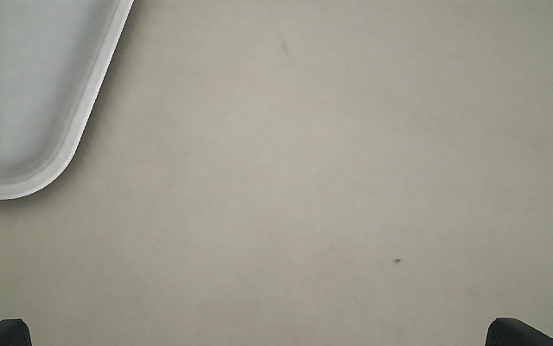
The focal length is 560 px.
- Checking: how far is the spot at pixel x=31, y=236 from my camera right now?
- about 26.3 cm
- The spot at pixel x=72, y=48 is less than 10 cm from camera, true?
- nope
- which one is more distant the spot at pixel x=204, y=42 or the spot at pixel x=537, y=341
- the spot at pixel x=204, y=42
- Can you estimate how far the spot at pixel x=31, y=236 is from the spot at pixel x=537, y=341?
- about 22.7 cm
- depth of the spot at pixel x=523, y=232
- about 27.1 cm
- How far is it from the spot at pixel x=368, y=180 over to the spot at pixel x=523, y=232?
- about 7.8 cm
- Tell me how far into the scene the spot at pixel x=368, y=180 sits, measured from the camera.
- about 27.7 cm
